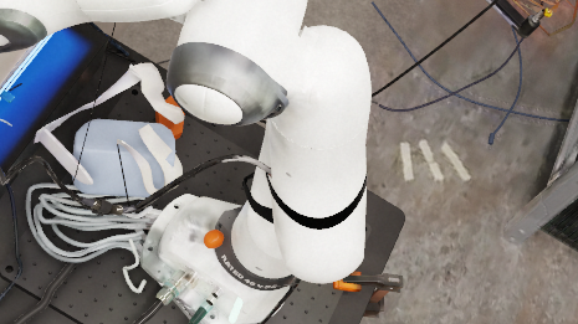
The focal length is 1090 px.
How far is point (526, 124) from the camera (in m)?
2.967
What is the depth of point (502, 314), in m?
2.624
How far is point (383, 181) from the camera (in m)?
2.721
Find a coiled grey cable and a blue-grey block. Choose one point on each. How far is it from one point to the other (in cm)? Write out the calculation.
Coiled grey cable: pixel (83, 226), depth ≈ 158.7 cm
Blue-grey block: pixel (102, 157), depth ≈ 158.5 cm
Difference across the image ≈ 10.5 cm
Depth difference = 158.7 - 158.5 = 0.2 cm
Straight-line distance = √(difference across the image² + depth difference²) = √(10.5² + 0.2²) = 10.5 cm
